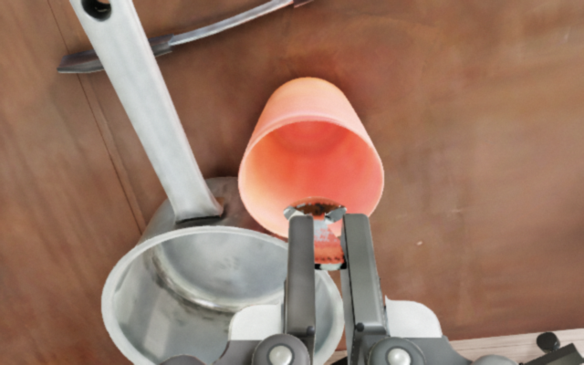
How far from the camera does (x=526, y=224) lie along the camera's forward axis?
1.248 feet

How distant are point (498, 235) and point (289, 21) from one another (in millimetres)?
230

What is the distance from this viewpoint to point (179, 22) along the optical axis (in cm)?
29.9

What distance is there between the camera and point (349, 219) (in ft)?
0.440

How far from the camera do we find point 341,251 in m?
0.137

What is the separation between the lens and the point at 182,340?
14.82 inches

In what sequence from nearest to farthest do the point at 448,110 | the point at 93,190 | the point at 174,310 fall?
the point at 448,110, the point at 93,190, the point at 174,310

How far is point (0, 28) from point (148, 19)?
91 mm

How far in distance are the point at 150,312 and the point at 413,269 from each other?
0.209 meters

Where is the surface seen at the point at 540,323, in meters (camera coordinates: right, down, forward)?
(0.219, 0.124, 0.439)

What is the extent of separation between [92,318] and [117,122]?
0.199 meters

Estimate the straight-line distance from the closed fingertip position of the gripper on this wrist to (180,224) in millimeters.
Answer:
171

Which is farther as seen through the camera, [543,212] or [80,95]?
[543,212]

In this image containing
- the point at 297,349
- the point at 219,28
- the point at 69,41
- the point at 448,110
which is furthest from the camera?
the point at 448,110

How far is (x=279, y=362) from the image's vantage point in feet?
0.330

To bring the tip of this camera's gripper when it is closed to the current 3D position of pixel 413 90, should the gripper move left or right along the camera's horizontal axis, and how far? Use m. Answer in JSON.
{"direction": "right", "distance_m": 0.069}

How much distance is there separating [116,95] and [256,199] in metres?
0.123

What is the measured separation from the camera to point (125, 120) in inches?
13.17

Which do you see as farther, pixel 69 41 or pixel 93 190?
pixel 93 190

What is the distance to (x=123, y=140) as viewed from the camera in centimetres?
34.3

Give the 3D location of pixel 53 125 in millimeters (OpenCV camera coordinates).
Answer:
(-161, -39, 337)

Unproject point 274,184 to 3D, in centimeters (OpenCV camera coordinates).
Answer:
(-1.1, 0.1, 30.5)

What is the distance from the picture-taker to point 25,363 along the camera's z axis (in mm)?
472

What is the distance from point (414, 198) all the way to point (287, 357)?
282 mm

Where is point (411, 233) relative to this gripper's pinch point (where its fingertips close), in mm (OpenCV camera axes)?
(83, 23, 241)

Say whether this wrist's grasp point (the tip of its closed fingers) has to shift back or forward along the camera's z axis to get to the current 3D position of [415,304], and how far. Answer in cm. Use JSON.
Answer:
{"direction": "back", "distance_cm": 2.7}

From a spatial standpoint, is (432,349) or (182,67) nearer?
(432,349)
